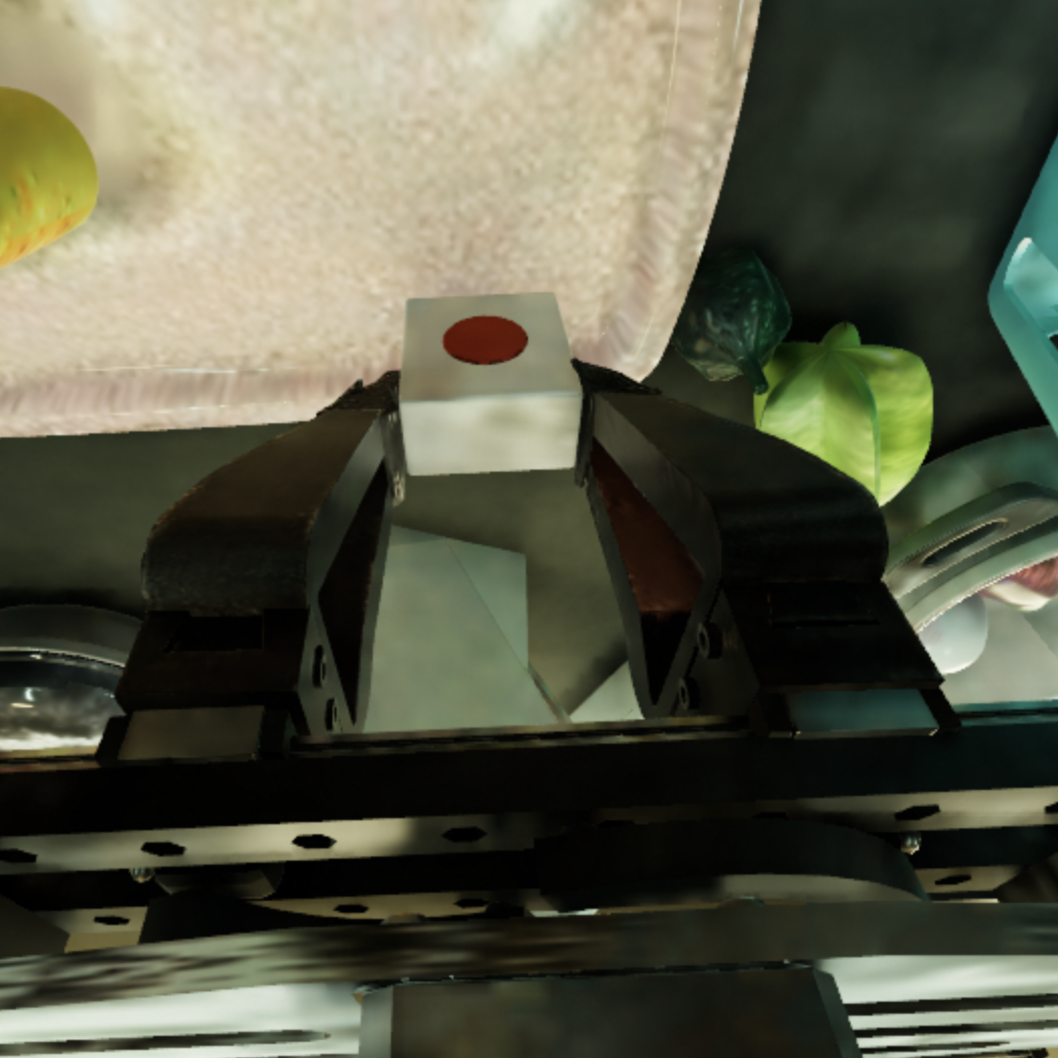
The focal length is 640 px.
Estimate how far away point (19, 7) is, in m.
0.126
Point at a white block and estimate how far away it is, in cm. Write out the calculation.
Pixel: (508, 400)
Opposite edges: (399, 387), (577, 378)
Size in pixels = sqrt((577 - 399)**2 + (387 - 378)**2) = 178 px
Real size ~ 3.4 cm
Distance from the camera = focal length * real size / size in pixels = 640 * 3.4 / 178 = 12.2 cm
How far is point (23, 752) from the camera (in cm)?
6.9
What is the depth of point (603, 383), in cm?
12.4
